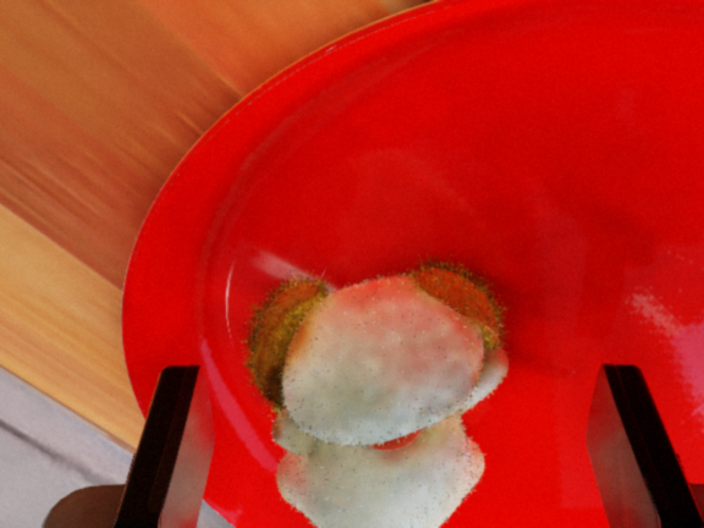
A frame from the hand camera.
- Given the white toy at (x=402, y=403) and the surface at (x=109, y=169), return the one farther from the camera. Reply in plain English.
- Of the white toy at (x=402, y=403) and the surface at (x=109, y=169), the camera is farther from the surface at (x=109, y=169).
- Find the real distance, not the image one, between the surface at (x=191, y=92) and the white toy at (x=402, y=403). Round it. Reply in plain English.
- The distance of the surface at (x=191, y=92) from the white toy at (x=402, y=403) is about 7cm.
- Where along the depth axis is the surface at (x=153, y=511), counting from the camera? Round it. Reply in plain English.
- The distance between the lens and the surface at (x=153, y=511) is 12cm.
- Estimate the extra distance from the camera to the surface at (x=539, y=479) compared with the surface at (x=227, y=0). Round it. Reply in plain English.
- Along the optical axis, the surface at (x=539, y=479) is offset behind the surface at (x=227, y=0) by 7cm.
